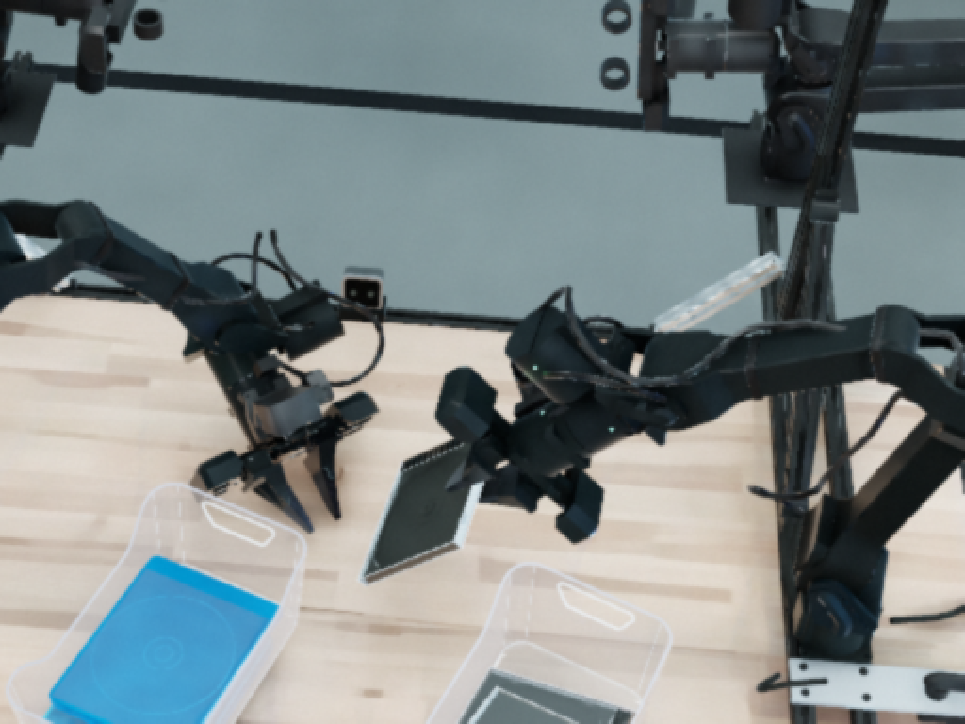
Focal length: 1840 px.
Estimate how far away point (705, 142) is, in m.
3.315
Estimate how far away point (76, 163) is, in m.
3.181
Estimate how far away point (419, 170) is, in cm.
321.9
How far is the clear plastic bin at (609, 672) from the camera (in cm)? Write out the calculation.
Real size ~ 15.7 cm
Edge pixels: (477, 640), (644, 715)
Apparent size = sqrt((644 - 477)**2 + (715 - 640)**2) = 183 px
Depth = focal length * real size / apparent size = 1840 * 15.7 / 183 = 157.9 cm
